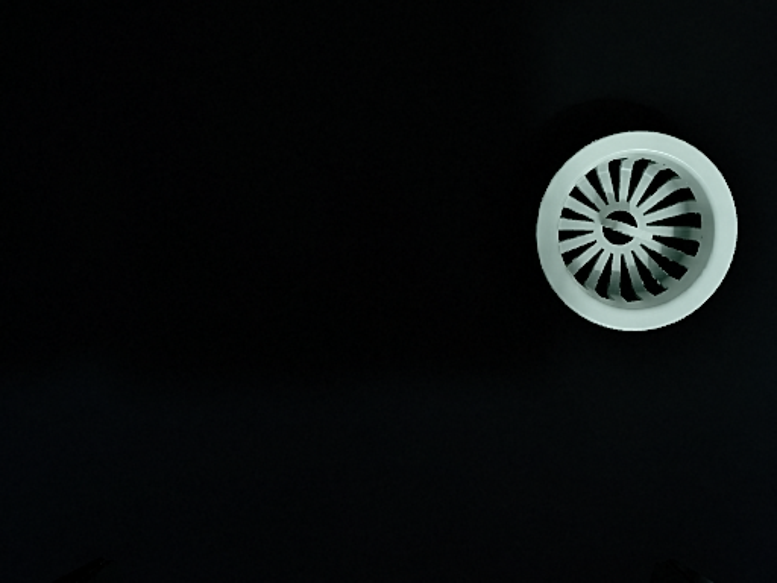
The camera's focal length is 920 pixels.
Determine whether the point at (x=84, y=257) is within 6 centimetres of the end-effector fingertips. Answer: no
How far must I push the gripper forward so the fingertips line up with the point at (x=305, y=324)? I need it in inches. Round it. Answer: 3 inches forward.
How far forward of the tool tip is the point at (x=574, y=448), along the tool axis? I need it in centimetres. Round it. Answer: Roughly 6 centimetres.
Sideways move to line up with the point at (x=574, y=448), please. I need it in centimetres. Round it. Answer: Maybe 4 centimetres to the right.
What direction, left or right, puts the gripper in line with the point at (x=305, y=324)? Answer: Hmm, left.
